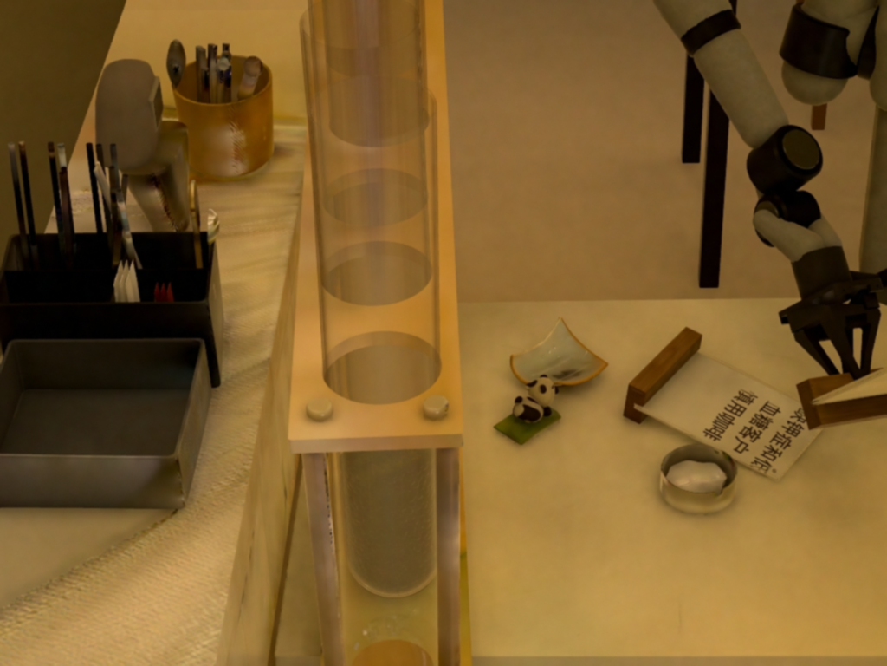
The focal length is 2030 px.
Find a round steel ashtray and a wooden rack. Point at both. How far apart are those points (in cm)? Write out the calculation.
Round steel ashtray: pixel (690, 481), depth: about 220.2 cm
Wooden rack: pixel (391, 344), depth: about 165.8 cm
Offset in the image plane: about 34.5 cm
Depth offset = 220.2 - 165.8 = 54.4 cm
Distance = sqrt(offset in the image plane^2 + depth offset^2) = sqrt(34.5^2 + 54.4^2) = 64.4 cm
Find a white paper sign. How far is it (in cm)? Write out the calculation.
Location: (730, 404)
Opposite edges: (647, 365), (794, 462)
Apparent size = sqrt((794 - 647)^2 + (462 - 365)^2) = 176 px
True size: about 19.8 cm
Depth = focal length * true size / apparent size = 2030 * 19.8 / 176 = 228.4 cm
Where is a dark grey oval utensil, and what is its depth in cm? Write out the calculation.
Location: (179, 56)
Opposite edges: (176, 39), (176, 88)
Apparent size = 88 - 39 = 49 px
True size: about 5.5 cm
Depth = focal length * true size / apparent size = 2030 * 5.5 / 49 = 227.9 cm
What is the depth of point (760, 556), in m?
2.117
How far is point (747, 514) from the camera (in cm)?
216.9
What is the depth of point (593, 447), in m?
2.266
